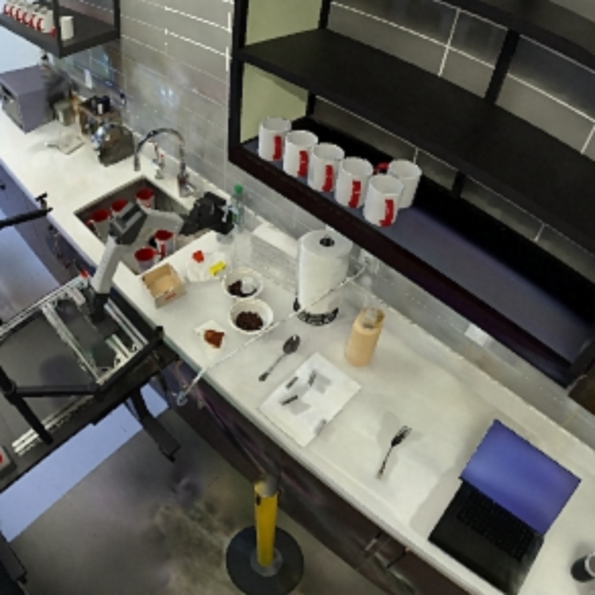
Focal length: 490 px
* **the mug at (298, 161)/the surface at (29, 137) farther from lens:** surface at (29, 137)
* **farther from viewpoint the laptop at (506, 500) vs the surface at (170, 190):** surface at (170, 190)
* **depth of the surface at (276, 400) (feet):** 5
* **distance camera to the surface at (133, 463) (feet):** 7
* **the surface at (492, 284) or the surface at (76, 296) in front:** surface at (492, 284)
